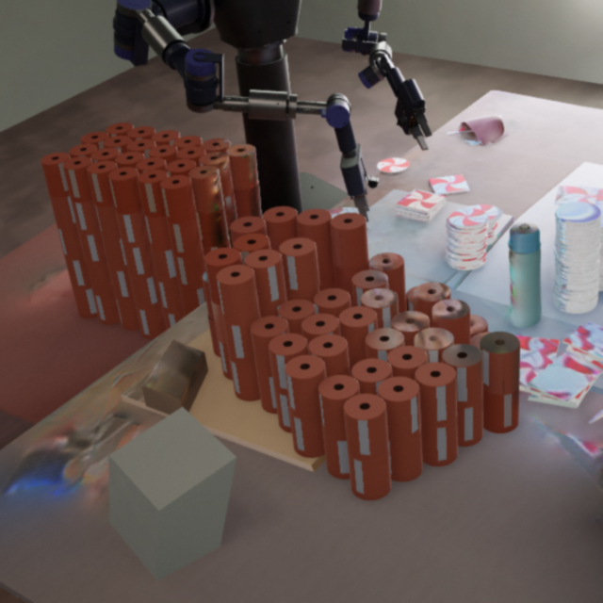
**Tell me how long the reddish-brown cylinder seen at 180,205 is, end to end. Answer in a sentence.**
Measured along its longest side, the reddish-brown cylinder seen at 180,205 is about 0.4 ft.

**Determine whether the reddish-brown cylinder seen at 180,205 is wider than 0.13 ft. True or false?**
True

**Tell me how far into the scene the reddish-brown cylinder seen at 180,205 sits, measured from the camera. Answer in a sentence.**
From where the picture was taken, the reddish-brown cylinder seen at 180,205 is about 8.9 ft away.

